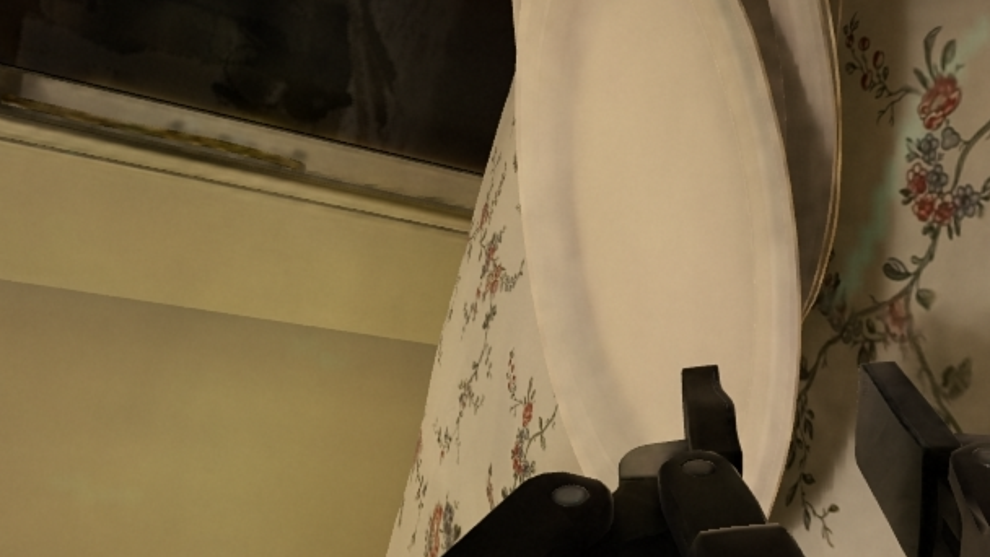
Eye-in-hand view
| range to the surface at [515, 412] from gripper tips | 36.6 centimetres |
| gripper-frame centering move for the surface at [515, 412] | left 9.5 centimetres, down 15.1 centimetres |
